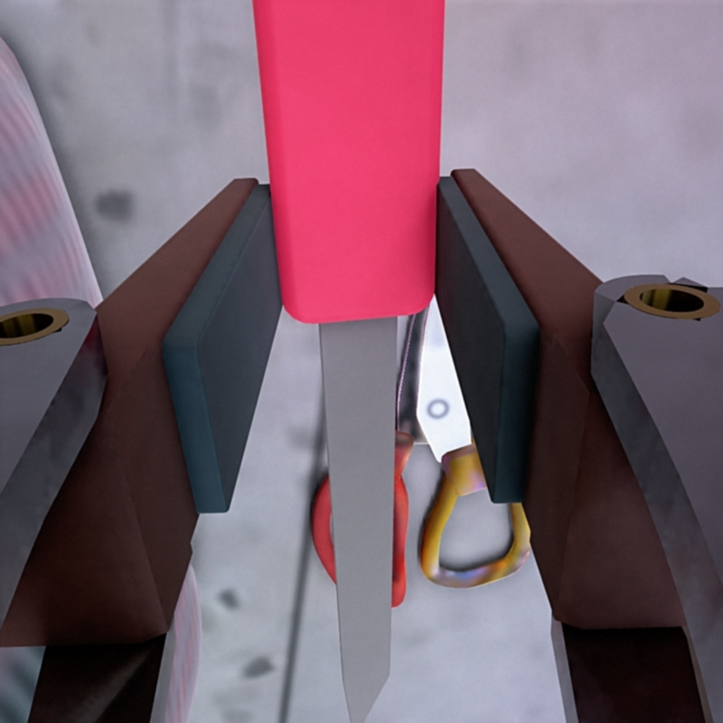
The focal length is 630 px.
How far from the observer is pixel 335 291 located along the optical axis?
0.106 metres

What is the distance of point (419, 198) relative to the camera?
0.100 metres

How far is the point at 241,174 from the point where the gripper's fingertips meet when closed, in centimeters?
14.3

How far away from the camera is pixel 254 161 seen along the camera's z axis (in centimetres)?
23.5

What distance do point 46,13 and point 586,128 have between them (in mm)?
193

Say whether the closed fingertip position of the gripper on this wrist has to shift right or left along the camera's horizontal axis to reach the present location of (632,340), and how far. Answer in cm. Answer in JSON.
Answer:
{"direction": "right", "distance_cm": 1.7}

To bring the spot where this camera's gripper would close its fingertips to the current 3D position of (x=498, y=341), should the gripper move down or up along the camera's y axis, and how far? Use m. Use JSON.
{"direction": "down", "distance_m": 0.019}

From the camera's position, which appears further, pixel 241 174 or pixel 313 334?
pixel 313 334

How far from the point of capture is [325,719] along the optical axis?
14.69 inches

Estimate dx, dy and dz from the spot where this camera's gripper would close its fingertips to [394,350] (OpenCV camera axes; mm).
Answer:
(7, 19, 10)

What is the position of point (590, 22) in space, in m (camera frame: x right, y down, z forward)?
(0.081, -0.120, 0.224)

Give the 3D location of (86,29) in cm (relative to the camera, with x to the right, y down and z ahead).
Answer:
(-9.2, -11.1, 21.2)

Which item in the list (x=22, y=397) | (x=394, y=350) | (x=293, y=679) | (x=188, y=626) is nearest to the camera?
(x=22, y=397)

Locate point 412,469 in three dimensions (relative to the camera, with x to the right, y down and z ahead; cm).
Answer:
(2.4, 5.1, 30.1)

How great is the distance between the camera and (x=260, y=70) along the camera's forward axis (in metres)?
0.090

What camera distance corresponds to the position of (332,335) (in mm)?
115

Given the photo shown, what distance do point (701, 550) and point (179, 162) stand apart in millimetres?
237

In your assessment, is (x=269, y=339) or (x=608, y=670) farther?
(x=269, y=339)

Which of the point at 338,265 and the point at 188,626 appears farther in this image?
the point at 188,626

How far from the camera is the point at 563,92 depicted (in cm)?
23.3

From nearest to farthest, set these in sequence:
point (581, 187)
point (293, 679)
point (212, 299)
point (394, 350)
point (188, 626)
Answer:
point (212, 299), point (394, 350), point (188, 626), point (581, 187), point (293, 679)

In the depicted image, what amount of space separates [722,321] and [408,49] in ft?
0.219

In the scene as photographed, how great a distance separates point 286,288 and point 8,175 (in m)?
0.098

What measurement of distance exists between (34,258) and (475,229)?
0.123 metres

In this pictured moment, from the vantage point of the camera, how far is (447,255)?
0.296ft

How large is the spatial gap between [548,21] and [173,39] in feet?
0.428

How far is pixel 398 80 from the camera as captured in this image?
91 mm
